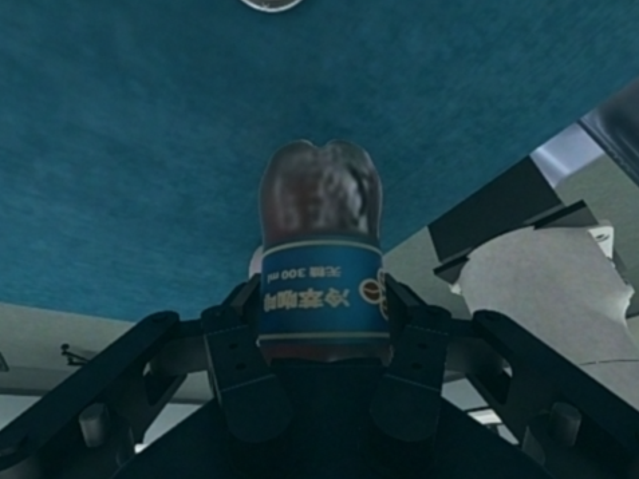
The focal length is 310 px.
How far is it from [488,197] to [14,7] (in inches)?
17.15

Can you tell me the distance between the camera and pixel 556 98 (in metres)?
0.22

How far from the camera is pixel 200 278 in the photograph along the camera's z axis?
401 millimetres

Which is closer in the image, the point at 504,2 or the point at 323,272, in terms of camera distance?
the point at 323,272

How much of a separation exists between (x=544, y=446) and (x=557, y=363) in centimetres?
2.4

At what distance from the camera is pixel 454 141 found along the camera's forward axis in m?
0.25

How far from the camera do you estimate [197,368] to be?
10.5 centimetres

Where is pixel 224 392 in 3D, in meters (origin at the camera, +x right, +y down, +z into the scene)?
(-0.019, 0.031, 0.062)

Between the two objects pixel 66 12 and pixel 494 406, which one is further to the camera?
pixel 66 12

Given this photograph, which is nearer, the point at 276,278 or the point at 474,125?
the point at 276,278

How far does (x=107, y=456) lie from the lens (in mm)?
64

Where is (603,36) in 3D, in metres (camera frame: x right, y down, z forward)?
(0.173, -0.123, 0.193)

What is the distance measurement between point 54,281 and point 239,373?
455mm

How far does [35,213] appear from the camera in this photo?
0.949 feet

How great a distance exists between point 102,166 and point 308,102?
6.98 inches

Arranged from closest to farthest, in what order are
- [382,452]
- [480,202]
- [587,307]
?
1. [382,452]
2. [587,307]
3. [480,202]

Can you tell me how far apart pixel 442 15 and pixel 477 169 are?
5.27 inches

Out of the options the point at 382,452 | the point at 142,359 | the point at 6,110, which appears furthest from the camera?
the point at 6,110

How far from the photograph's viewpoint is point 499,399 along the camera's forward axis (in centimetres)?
9.5

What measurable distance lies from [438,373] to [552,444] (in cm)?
2.8

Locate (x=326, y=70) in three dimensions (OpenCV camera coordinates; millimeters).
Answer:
(4, -108, 199)

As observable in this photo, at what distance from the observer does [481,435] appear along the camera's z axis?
0.204ft

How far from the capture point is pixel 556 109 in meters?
0.23
